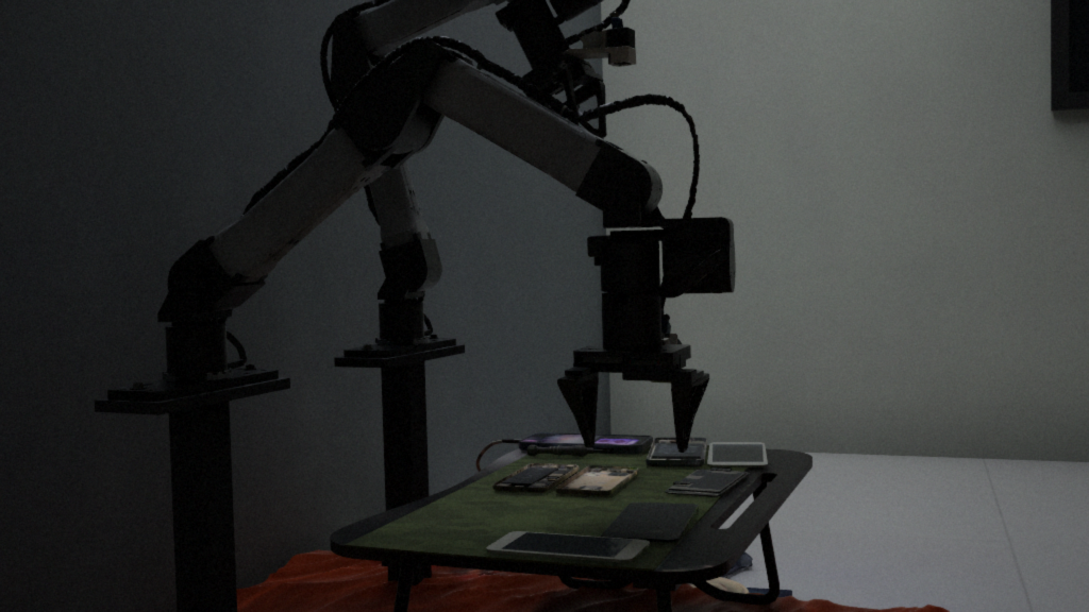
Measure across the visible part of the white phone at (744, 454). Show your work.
Actual size ≈ 7.3 cm
Edges: (708, 454), (766, 454)
Apparent size = 766 - 708 = 58 px
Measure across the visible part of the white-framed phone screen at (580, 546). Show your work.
Actual size ≈ 14.1 cm
Edges: (494, 541), (642, 551)
Apparent size = √((642 - 494)² + (551 - 541)²) = 148 px
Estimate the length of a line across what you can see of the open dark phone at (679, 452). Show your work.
Actual size ≈ 7.5 cm
Edges: (648, 452), (705, 452)
Apparent size = 705 - 648 = 57 px
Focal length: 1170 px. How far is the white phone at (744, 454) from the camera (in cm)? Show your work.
Depth = focal length × actual size / apparent size = 1170 × 7.3 / 58 = 147.3 cm
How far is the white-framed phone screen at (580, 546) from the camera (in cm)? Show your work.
Depth = focal length × actual size / apparent size = 1170 × 14.1 / 148 = 111.5 cm
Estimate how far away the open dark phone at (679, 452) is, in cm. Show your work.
Depth = focal length × actual size / apparent size = 1170 × 7.5 / 57 = 153.9 cm
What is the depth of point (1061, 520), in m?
2.404
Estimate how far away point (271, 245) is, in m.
1.202
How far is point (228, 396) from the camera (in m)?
1.238
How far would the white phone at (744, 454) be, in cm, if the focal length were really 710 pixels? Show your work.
Depth = focal length × actual size / apparent size = 710 × 7.3 / 58 = 89.4 cm
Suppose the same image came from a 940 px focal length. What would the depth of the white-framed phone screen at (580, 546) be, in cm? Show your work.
Depth = focal length × actual size / apparent size = 940 × 14.1 / 148 = 89.6 cm
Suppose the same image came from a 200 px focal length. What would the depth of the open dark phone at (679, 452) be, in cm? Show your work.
Depth = focal length × actual size / apparent size = 200 × 7.5 / 57 = 26.3 cm
